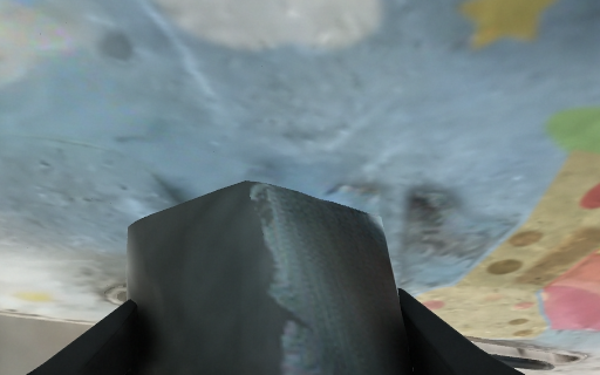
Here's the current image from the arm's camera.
Distance of point (20, 31) from the lens? ~0.118 meters
Distance of point (109, 327) from the lens? ~0.096 meters
Which of these two is further from the camera: point (387, 124), point (224, 43)? point (387, 124)
Less than 0.11 meters from the camera: is that where point (390, 103) is? no
